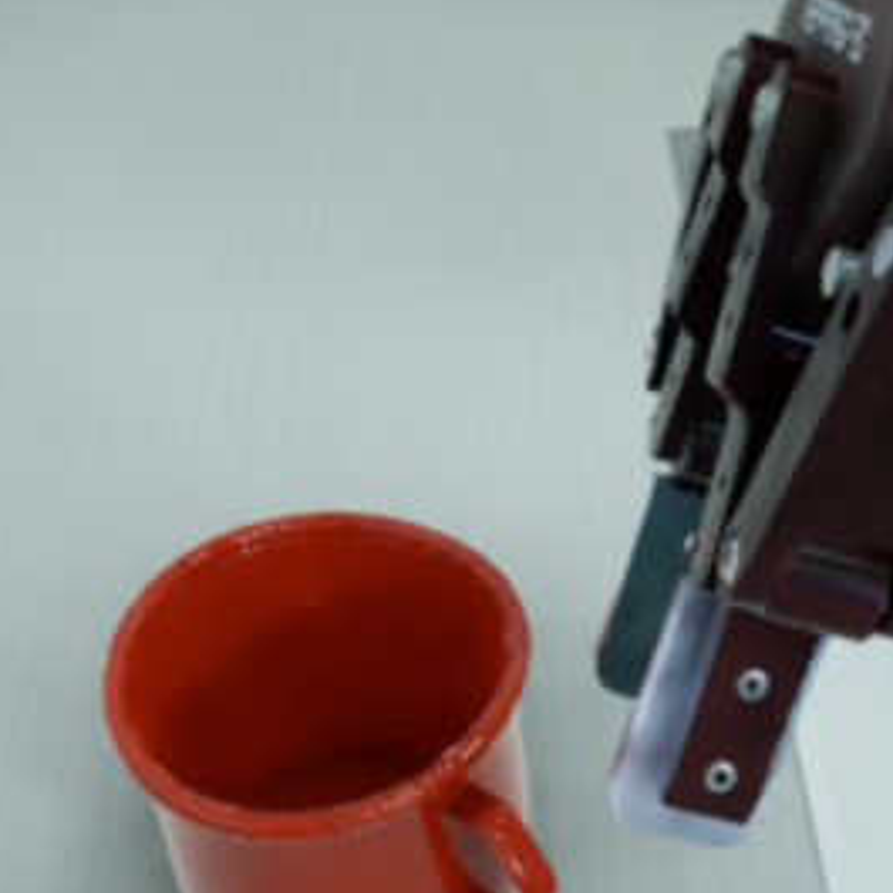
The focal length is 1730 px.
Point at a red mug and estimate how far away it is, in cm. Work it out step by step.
Position in the image: (348, 860)
Edges: (165, 841), (528, 673)
Span in the image = sqrt((528 - 165)**2 + (841 - 673)**2) = 400 px
Actual span ~ 8.4 cm
Distance from the camera = focal length * actual span / span in the image = 1730 * 8.4 / 400 = 36.3 cm
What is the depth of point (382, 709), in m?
0.439
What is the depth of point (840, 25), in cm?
23.1
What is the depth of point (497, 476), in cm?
53.5
